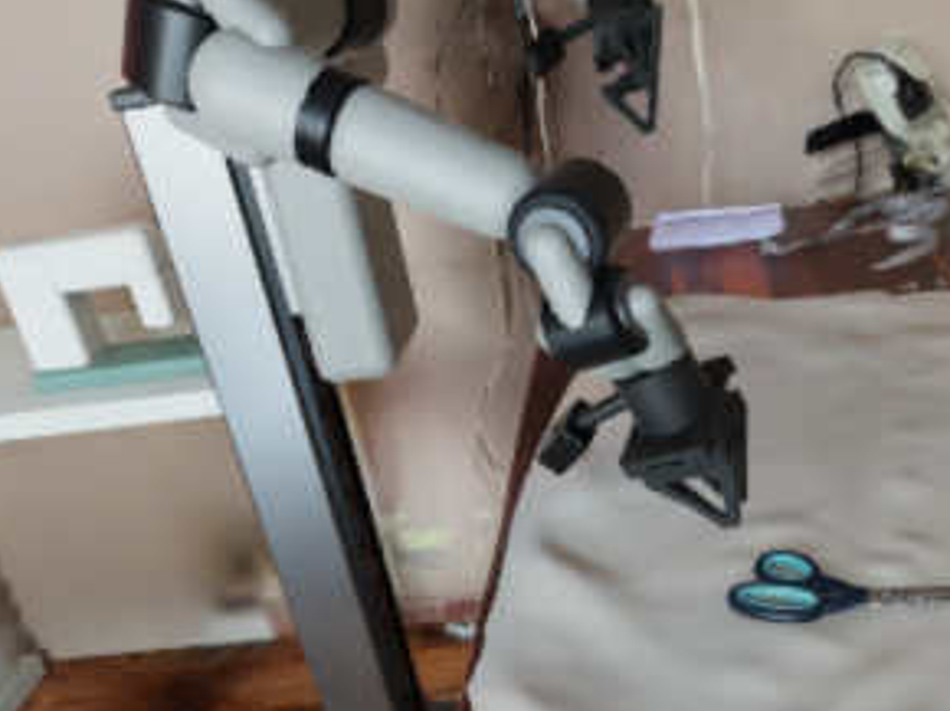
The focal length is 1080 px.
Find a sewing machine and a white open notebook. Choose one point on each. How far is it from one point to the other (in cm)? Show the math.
Sewing machine: at (54, 326), depth ≈ 163.2 cm
White open notebook: at (669, 237), depth ≈ 170.6 cm
Gap in the image plane ≈ 94.9 cm
Depth gap = 170.6 − 163.2 = 7.4 cm
Straight-line distance = √(gap in the image plane² + depth gap²) = √(94.9² + 7.4²) = 95.2 cm
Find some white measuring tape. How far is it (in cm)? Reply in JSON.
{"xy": [909, 211], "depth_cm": 170.8}
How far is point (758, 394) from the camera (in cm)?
120.0
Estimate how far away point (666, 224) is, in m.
1.76
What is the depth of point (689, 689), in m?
0.78
